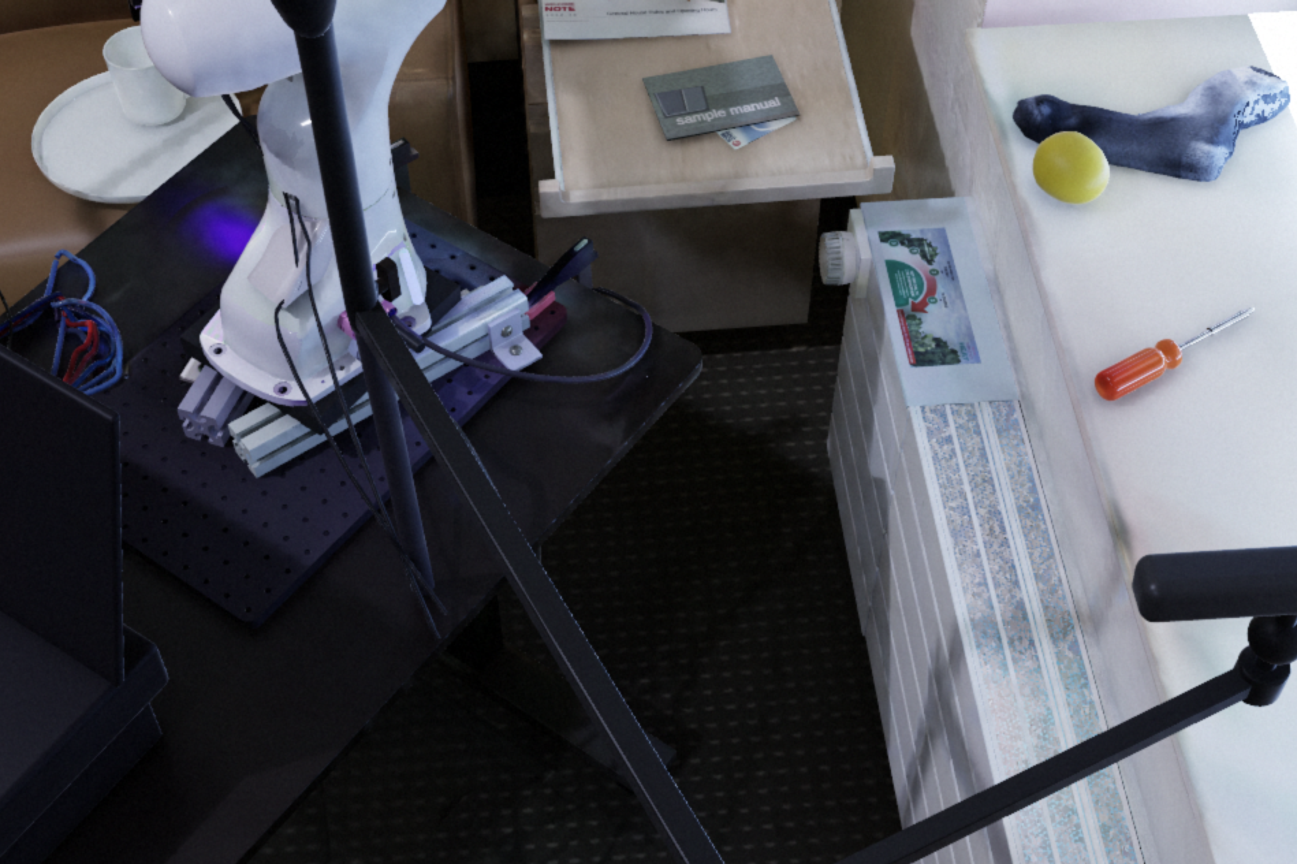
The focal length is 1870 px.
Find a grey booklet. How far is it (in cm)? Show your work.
Pixel: (729, 99)
Edges: (654, 109), (785, 84)
Span in the image = √((785 - 654)² + (109 - 84)²) = 133 px
Real span ≈ 15.2 cm
Distance from the camera = focal length · real span / span in the image = 1870 · 15.2 / 133 = 213.7 cm
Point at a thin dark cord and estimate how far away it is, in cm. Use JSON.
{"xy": [494, 368], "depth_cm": 172.1}
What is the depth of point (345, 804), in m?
2.358
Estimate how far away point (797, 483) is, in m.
2.647
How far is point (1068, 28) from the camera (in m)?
2.043
